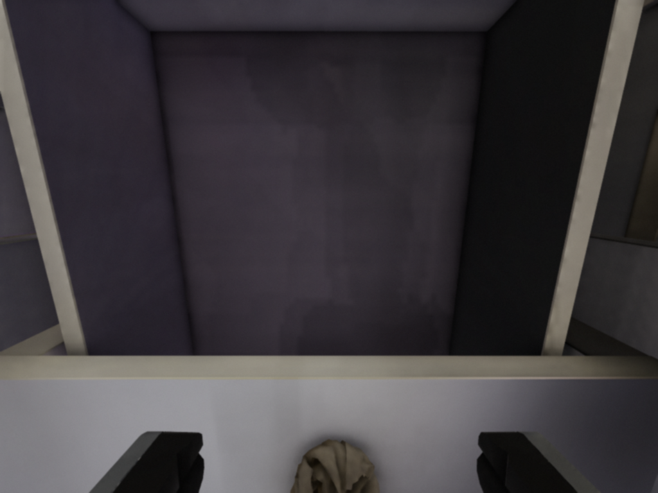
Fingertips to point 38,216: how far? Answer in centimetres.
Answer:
The distance separating point 38,216 from the fingertips is 24.3cm.
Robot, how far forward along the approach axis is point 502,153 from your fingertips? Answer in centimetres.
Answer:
In the gripper's forward direction, the gap from the tips to point 502,153 measures 17.9cm.
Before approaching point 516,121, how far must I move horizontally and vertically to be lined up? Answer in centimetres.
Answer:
The planar move that aligns the end effector with point 516,121 is 16.6cm right and 15.5cm up.
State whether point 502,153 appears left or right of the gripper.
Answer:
From the hand's current position, point 502,153 is to the right.
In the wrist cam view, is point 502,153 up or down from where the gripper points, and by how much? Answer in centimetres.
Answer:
In the end effector frame, the vertical misalignment between the approach axis and point 502,153 is 13.2cm up.
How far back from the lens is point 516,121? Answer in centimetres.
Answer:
The camera is separated from point 516,121 by 21.7cm.
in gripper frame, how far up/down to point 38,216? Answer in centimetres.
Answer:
In the end effector's frame, the vertical correction needed to align with point 38,216 is 7.0cm up.
